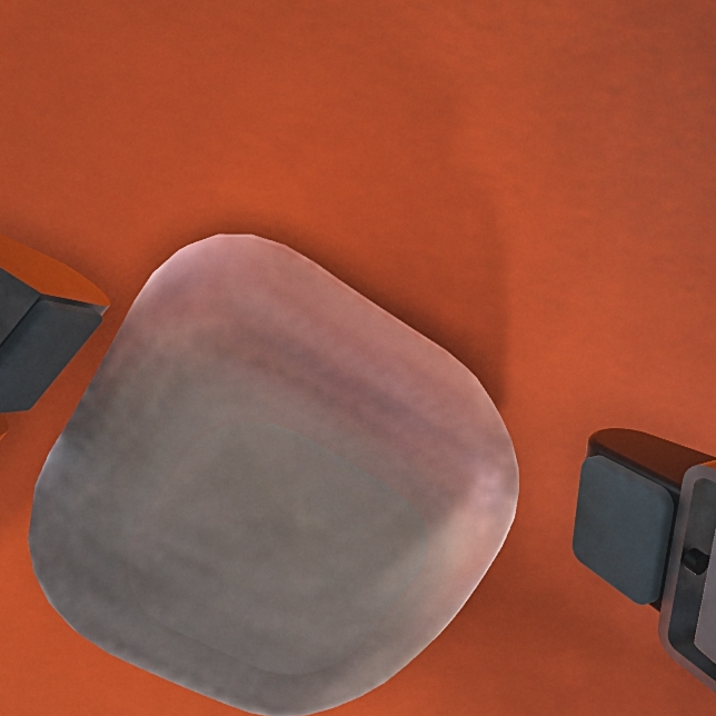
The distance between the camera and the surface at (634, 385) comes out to 5.8 inches.
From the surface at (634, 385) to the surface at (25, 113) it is 5.9 inches.
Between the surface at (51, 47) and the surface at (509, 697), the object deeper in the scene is the surface at (509, 697).
